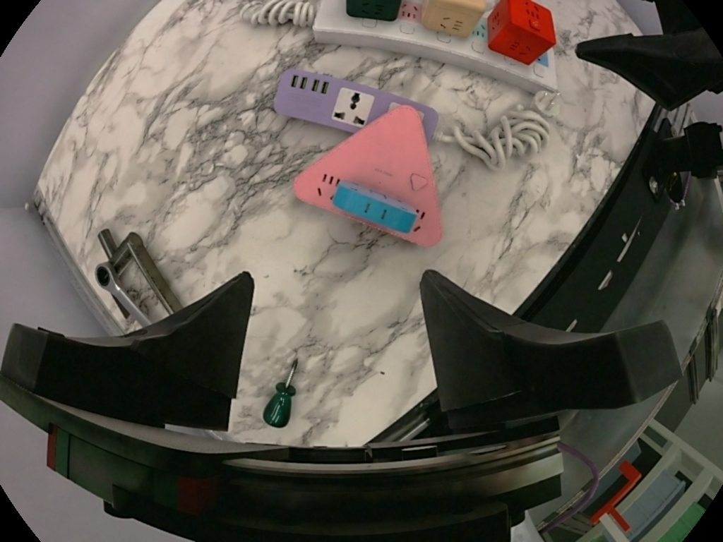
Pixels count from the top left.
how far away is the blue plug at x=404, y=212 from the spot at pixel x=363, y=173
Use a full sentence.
The estimated distance from the blue plug at x=404, y=212 to the spot at pixel x=363, y=173 is 6.9 cm.
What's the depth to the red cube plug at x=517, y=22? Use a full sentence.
The distance between the lens and the red cube plug at x=517, y=22 is 18.3 cm.
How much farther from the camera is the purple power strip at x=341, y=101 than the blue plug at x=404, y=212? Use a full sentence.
The purple power strip at x=341, y=101 sits deeper in the scene than the blue plug at x=404, y=212, by 3.8 cm.
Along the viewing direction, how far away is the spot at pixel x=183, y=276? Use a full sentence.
The camera sees the spot at pixel x=183, y=276 at a depth of 30.0 cm.
